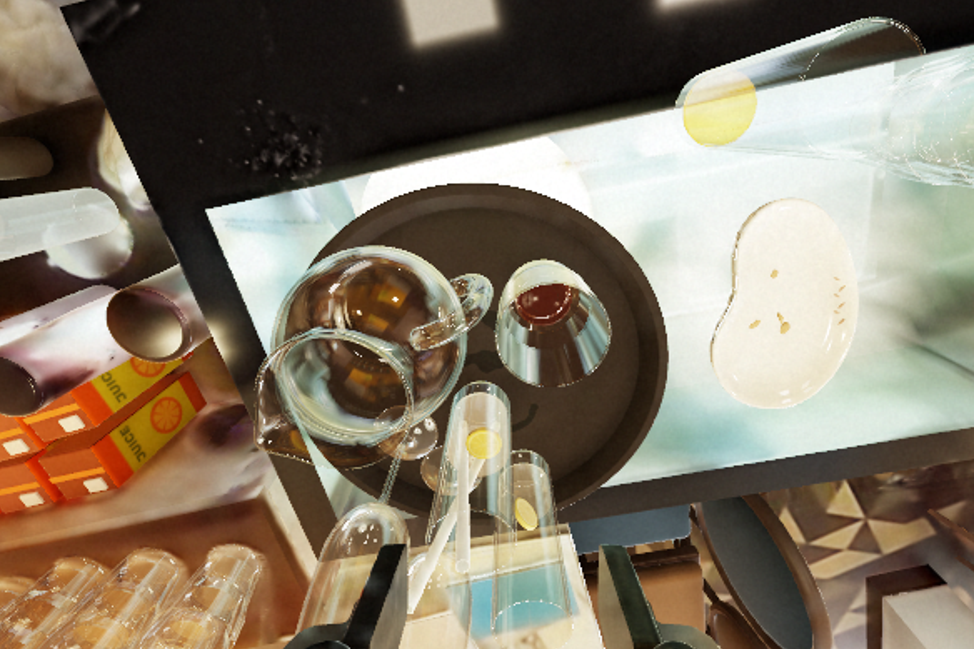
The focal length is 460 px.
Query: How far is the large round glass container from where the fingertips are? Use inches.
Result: 6.2 inches
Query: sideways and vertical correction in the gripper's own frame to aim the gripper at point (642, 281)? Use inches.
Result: right 4.7 inches, then up 3.2 inches
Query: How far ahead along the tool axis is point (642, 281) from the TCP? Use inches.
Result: 10.4 inches
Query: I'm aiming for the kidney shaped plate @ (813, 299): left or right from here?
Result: right
